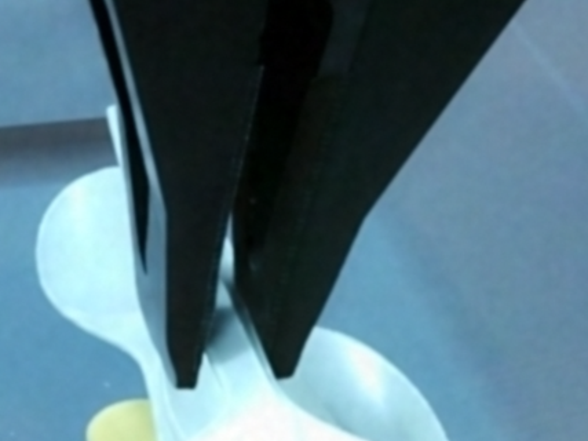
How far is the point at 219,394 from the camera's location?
0.460 metres

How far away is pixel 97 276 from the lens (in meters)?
0.525

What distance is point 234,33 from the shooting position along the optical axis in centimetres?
33.8

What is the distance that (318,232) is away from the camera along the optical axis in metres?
0.367

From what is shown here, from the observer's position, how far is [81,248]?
52.9 cm

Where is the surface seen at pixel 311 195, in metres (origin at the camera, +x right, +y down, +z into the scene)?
(0.002, -0.003, 0.361)

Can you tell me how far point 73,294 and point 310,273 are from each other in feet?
0.492

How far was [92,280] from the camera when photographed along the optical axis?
0.524m

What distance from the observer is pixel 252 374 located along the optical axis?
367mm

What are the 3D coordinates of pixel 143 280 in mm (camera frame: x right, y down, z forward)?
(-21, 8, 388)

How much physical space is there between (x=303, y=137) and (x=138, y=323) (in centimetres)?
13.6

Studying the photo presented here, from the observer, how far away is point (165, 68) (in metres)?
0.341

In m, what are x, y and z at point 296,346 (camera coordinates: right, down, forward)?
(0.000, 0.017, 0.384)

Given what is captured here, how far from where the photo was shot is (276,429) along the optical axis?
0.356 meters
